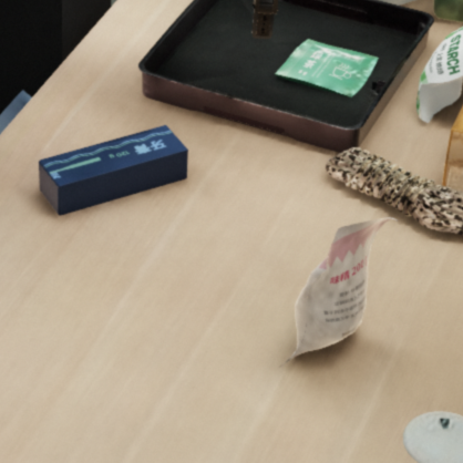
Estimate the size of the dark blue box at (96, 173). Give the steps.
Actual size ~ 16.5 cm
Opposite edges: (40, 190), (187, 148)
Size in pixels = sqrt((187 - 40)**2 + (190 - 148)**2) = 153 px
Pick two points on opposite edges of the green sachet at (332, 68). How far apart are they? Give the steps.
Actual size ~ 9.7 cm
Opposite edges: (289, 56), (367, 78)
Size in pixels = sqrt((367 - 289)**2 + (78 - 56)**2) = 81 px
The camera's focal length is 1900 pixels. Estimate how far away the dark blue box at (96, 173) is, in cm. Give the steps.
Distance from the camera = focal length * actual size / size in pixels = 1900 * 16.5 / 153 = 204.9 cm
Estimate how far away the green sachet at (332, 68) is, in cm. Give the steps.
Distance from the camera = focal length * actual size / size in pixels = 1900 * 9.7 / 81 = 227.5 cm
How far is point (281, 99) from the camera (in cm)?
220.1
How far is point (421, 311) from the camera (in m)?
1.91
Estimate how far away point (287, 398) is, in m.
1.80
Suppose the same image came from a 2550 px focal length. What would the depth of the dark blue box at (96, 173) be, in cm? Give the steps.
Distance from the camera = focal length * actual size / size in pixels = 2550 * 16.5 / 153 = 275.0 cm
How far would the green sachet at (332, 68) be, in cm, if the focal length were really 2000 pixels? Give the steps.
Distance from the camera = focal length * actual size / size in pixels = 2000 * 9.7 / 81 = 239.5 cm
